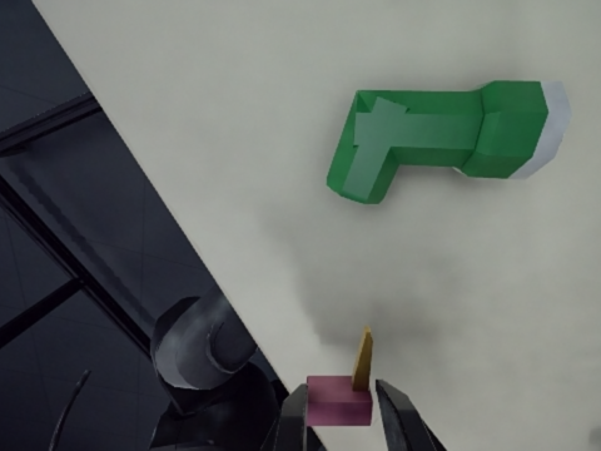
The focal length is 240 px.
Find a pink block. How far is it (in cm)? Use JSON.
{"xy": [331, 407], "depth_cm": 10.3}
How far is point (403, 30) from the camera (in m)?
0.08
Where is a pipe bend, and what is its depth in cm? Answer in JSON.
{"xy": [490, 147], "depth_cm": 7.0}
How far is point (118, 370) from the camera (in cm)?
132.7
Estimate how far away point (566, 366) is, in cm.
15.8
